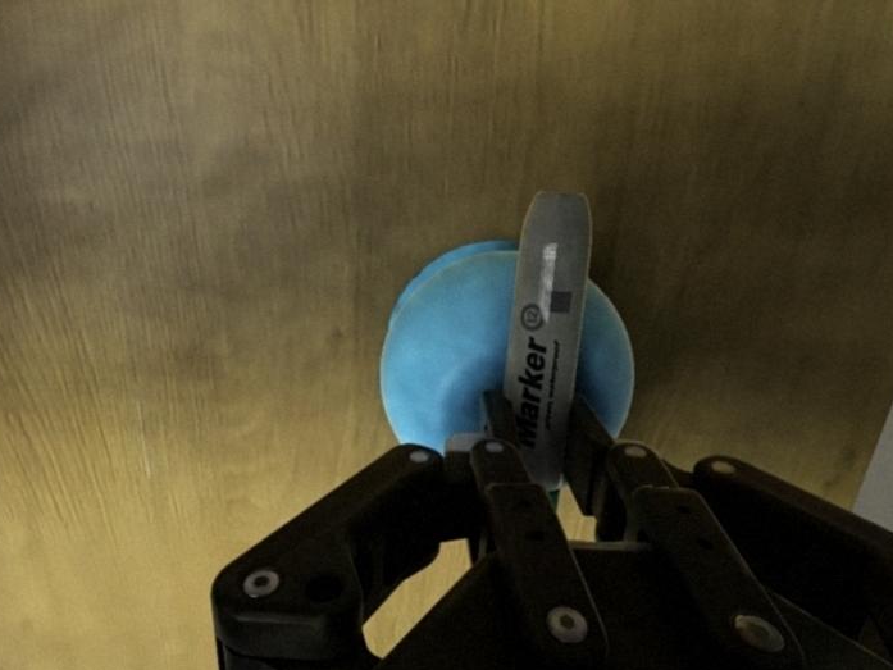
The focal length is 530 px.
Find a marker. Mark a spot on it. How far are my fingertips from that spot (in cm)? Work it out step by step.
Where the fingertips would meet: at (529, 421), depth ≈ 17.3 cm
Marker: at (541, 291), depth ≈ 14.5 cm
Forward = object depth − fingertip depth = 14.5 − 17.3 = -2.8 cm
Right of the fingertips ≈ -0.2 cm
Down from the fingertips ≈ -3.8 cm
Total distance = √(forward² + right² + down²) = √((-2.8)² + (-0.2)² + (-3.8)²) = 4.7 cm
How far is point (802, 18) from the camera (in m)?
0.202
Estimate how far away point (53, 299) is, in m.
0.239
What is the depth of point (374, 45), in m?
0.205
